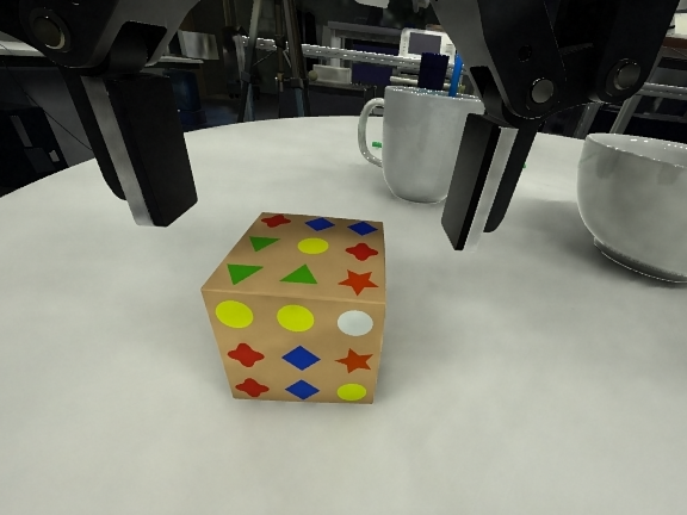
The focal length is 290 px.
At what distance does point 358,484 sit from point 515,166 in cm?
10.8

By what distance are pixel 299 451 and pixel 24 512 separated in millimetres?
73

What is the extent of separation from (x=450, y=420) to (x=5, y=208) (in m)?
0.324

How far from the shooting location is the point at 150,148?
0.083 m

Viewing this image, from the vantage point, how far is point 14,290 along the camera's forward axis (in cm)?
17.0

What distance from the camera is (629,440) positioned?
10.1 centimetres

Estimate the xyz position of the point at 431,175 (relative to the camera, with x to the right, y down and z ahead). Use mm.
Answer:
(83, -74, 258)

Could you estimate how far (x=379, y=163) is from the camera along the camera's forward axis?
1.057 ft

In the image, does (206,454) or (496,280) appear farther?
(496,280)

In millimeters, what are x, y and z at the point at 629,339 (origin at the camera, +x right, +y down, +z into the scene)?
(160, 45, 143)

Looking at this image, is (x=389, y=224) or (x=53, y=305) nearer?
(x=53, y=305)

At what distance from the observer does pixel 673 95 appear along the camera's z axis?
106.7 centimetres

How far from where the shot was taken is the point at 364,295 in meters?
0.088

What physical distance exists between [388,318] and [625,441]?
10.8cm

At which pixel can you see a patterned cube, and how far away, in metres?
[319,291], 0.089 metres

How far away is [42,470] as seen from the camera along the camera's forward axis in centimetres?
10.2

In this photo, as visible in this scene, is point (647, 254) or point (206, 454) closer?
point (206, 454)

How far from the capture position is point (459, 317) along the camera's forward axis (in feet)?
0.512
